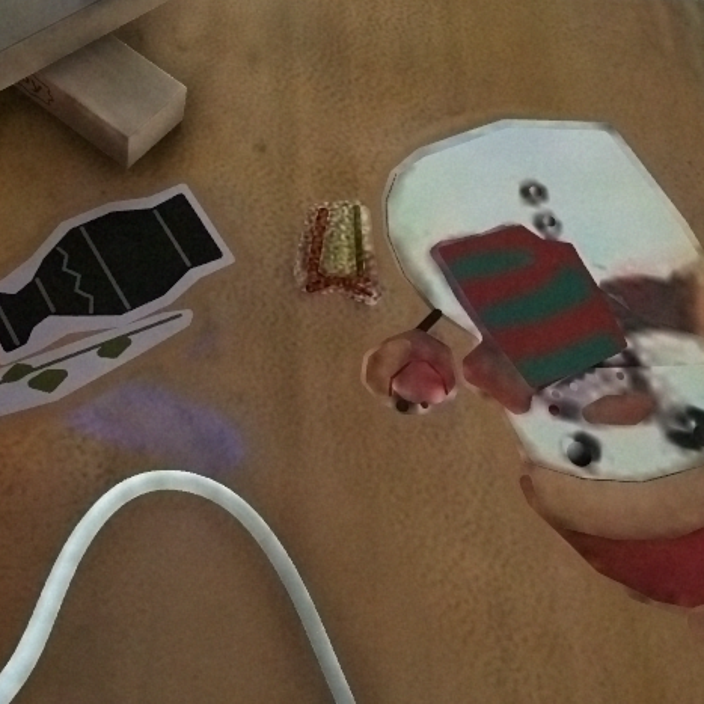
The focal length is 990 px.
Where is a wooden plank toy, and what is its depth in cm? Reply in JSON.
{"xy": [110, 82], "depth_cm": 27.0}
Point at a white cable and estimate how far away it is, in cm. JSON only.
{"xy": [8, 680], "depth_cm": 13.1}
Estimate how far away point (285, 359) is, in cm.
25.0
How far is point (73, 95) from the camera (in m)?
0.266
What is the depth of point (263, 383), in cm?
24.6
